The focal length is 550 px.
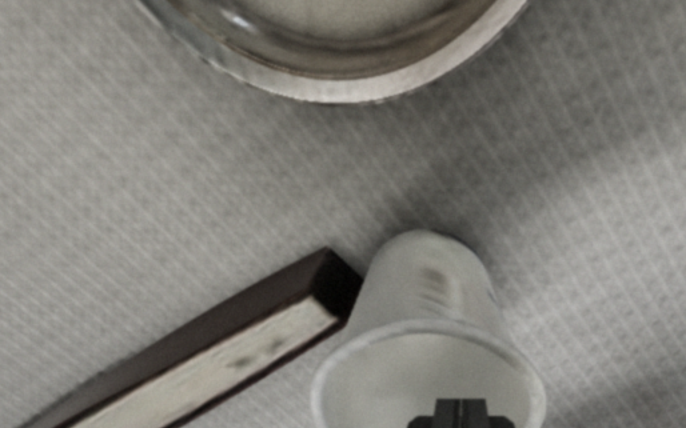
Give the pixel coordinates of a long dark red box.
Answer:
[272, 327]

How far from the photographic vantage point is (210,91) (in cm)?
21.9

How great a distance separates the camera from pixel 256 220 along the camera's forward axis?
0.790 ft

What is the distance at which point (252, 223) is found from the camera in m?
0.242

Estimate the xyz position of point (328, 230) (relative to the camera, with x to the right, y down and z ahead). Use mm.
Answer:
(-4, 8, 236)

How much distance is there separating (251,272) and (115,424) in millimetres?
97

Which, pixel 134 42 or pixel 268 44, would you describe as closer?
pixel 268 44

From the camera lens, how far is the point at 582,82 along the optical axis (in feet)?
0.622

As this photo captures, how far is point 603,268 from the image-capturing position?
0.721 ft

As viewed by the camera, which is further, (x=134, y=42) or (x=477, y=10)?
(x=134, y=42)

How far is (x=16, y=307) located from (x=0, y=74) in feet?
0.367

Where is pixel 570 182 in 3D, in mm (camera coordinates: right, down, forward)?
(91, -13, 206)

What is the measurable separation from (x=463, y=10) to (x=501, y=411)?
0.133m

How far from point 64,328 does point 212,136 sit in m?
0.133

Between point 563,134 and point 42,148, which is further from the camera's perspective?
point 42,148

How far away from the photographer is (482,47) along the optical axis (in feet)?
0.510

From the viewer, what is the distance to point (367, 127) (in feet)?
0.700

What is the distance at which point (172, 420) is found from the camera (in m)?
0.261

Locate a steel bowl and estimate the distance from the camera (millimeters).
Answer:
[359, 72], 168 millimeters
